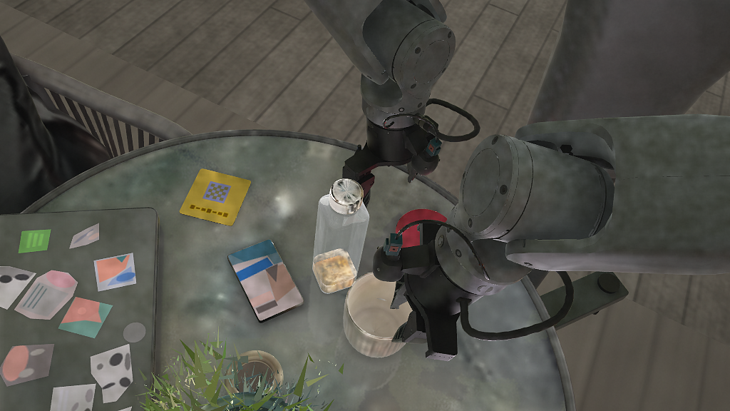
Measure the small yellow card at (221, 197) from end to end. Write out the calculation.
Physical size ≈ 7.8 cm
Opposite edges: (189, 190), (242, 203)
Size in the image = √((242 − 189)² + (203 − 190)²) = 55 px
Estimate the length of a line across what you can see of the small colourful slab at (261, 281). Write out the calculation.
Physical size ≈ 6.4 cm
Opposite edges: (243, 290), (287, 269)
Size in the image = √((287 − 243)² + (290 − 269)²) = 49 px
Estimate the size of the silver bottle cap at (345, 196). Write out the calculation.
Physical size ≈ 4.0 cm
Opposite edges: (343, 213), (348, 179)
Size in the image = √((348 − 343)² + (213 − 179)²) = 34 px
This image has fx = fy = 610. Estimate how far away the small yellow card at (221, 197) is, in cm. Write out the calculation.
Depth = focal length × physical size ÷ size in the image = 610 × 7.8 ÷ 55 = 86.5 cm
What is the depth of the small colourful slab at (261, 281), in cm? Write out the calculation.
Depth = focal length × physical size ÷ size in the image = 610 × 6.4 ÷ 49 = 79.7 cm
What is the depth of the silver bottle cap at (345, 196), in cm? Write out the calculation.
Depth = focal length × physical size ÷ size in the image = 610 × 4.0 ÷ 34 = 71.8 cm
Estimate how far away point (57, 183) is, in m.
0.951
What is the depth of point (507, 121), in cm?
209.2
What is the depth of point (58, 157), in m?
0.972
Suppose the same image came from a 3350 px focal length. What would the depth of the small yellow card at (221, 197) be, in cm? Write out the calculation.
Depth = focal length × physical size ÷ size in the image = 3350 × 7.8 ÷ 55 = 475.1 cm
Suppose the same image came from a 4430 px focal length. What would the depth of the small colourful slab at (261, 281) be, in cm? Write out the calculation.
Depth = focal length × physical size ÷ size in the image = 4430 × 6.4 ÷ 49 = 578.6 cm
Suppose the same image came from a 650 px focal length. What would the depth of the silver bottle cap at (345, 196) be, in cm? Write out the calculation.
Depth = focal length × physical size ÷ size in the image = 650 × 4.0 ÷ 34 = 76.5 cm
